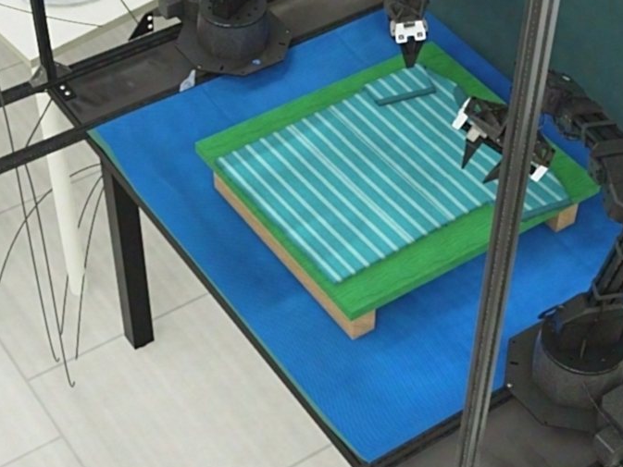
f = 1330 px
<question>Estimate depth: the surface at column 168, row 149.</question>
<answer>2.30 m</answer>
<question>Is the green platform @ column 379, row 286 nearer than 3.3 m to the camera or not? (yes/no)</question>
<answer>Yes</answer>
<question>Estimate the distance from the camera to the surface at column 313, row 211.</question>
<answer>2.06 m</answer>
